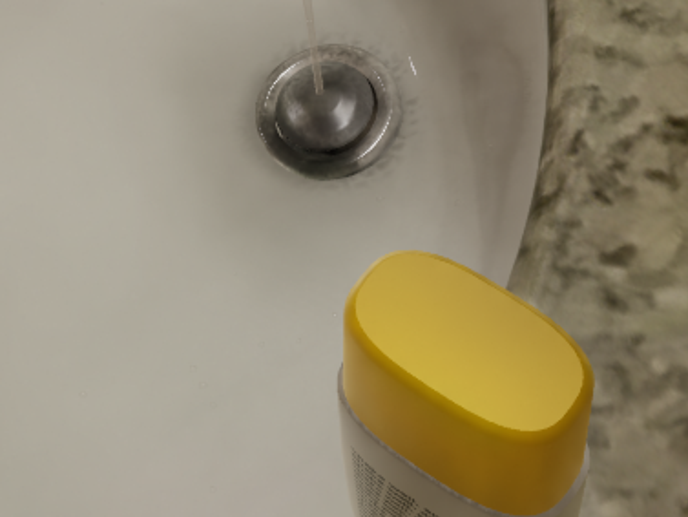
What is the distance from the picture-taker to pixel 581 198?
1.079ft

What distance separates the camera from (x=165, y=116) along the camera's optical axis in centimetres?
52.3

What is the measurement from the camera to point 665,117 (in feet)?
1.105

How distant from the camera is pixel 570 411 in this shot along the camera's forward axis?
0.609ft

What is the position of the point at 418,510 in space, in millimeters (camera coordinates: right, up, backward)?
(12, -39, -230)

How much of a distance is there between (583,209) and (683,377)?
0.043 metres

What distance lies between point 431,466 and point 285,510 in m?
0.231

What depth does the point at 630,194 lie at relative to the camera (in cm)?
32.9

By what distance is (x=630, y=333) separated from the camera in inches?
12.38

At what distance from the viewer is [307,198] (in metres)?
0.508

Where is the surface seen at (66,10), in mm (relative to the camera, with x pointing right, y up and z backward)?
(-102, 91, -538)

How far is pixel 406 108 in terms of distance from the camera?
51.9 cm

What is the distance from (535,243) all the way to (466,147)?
17.7cm

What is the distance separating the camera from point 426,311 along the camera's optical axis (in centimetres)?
19.2

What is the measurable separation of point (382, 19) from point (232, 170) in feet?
0.260

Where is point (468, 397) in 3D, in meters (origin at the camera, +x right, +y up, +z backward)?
(0.016, -0.017, -0.187)
